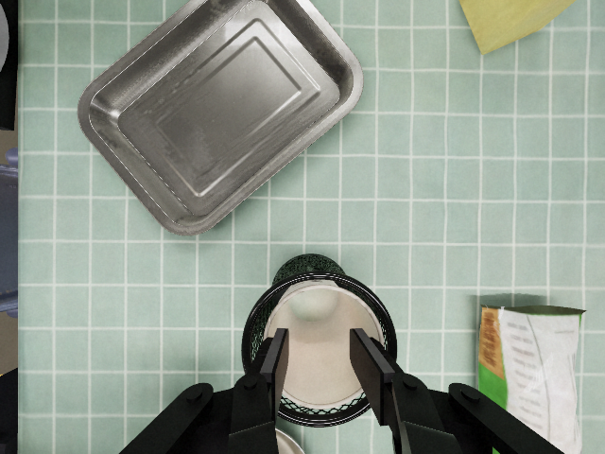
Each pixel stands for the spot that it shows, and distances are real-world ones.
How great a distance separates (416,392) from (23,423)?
0.402m

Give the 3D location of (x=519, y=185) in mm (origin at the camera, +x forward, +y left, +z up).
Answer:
(204, -239, 45)

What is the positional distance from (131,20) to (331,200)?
0.294 m

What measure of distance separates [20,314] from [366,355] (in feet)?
1.172

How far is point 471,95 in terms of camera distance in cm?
20.4

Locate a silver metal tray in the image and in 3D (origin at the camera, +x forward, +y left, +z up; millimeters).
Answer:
[146,85], at (198, 167, 151)

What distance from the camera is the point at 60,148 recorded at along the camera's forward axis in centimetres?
20.1

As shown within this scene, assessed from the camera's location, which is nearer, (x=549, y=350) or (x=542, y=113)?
(x=549, y=350)

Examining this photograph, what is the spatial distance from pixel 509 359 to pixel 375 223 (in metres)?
0.173

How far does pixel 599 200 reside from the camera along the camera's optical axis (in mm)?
204

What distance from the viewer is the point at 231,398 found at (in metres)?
0.070

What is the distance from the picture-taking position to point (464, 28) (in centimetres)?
20.3

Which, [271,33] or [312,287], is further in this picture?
[271,33]

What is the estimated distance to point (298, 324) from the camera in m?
0.180

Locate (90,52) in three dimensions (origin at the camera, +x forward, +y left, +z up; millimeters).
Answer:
(201, 231, 190)

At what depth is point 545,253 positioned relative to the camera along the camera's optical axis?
0.205 m

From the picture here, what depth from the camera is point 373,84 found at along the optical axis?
0.665 ft

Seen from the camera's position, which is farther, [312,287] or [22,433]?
[22,433]
